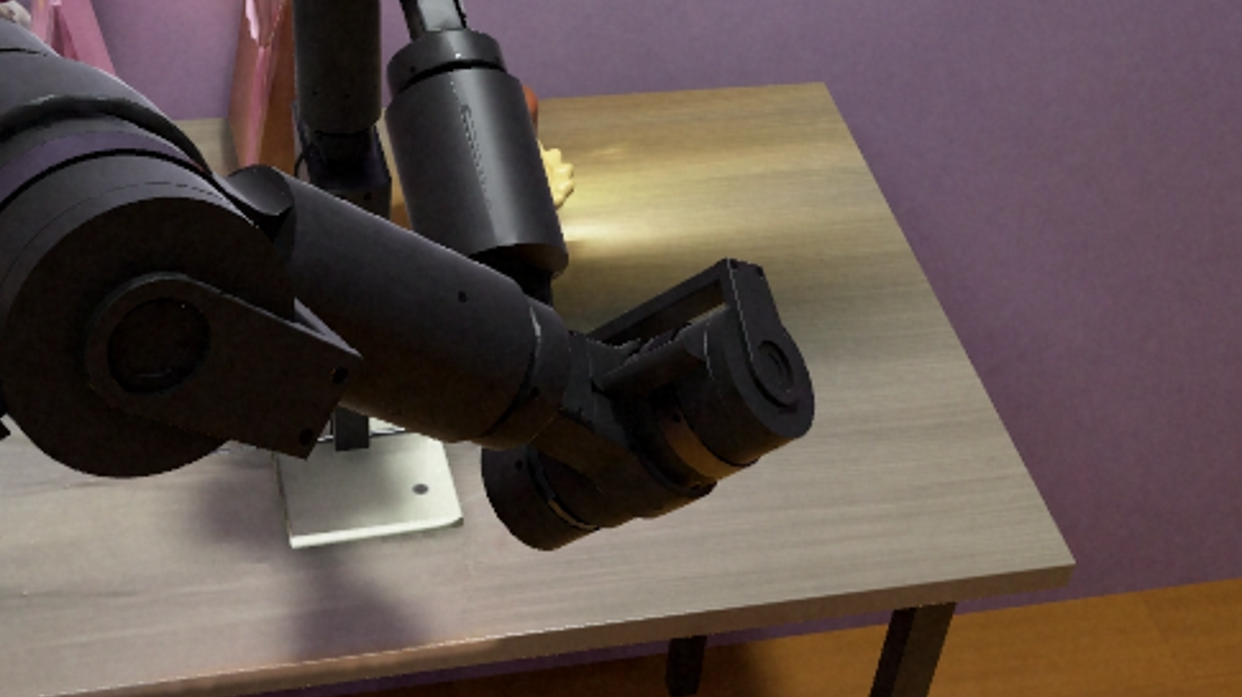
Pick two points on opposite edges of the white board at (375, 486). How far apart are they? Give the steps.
Real span ≈ 10.9 cm
Edge pixels: (282, 499), (452, 477)
Apparent span = √((452 − 282)² + (499 − 477)²) = 171 px
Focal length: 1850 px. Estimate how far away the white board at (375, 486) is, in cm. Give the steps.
Distance = focal length × real span / apparent span = 1850 × 10.9 / 171 = 117.9 cm
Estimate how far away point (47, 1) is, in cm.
121.3
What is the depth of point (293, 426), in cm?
53.7
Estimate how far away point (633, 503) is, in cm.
82.1
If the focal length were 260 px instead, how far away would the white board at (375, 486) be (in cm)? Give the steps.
Distance = focal length × real span / apparent span = 260 × 10.9 / 171 = 16.6 cm
